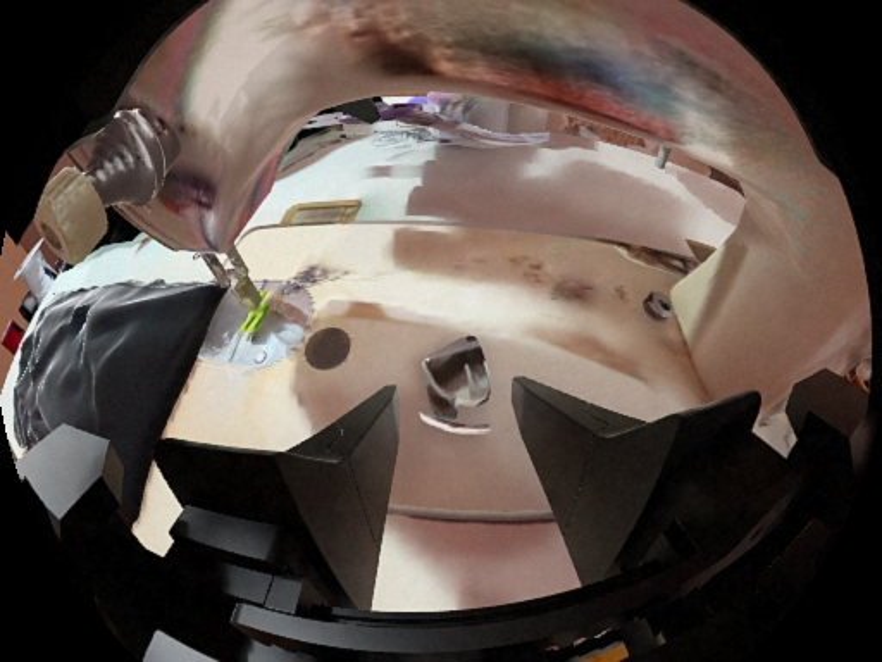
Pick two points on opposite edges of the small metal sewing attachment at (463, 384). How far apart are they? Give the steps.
Real size ≈ 2.7 cm
Edge pixels: (429, 384), (490, 384)
Size in the image = 490 − 429 = 61 px
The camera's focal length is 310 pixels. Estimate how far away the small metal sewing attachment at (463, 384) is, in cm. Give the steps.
Depth = focal length × real size / size in the image = 310 × 2.7 / 61 = 13.7 cm
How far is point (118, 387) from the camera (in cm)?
10.9
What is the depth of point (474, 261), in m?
0.19
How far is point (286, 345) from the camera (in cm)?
15.3
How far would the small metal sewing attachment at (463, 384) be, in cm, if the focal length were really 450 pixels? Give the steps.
Depth = focal length × real size / size in the image = 450 × 2.7 / 61 = 19.9 cm
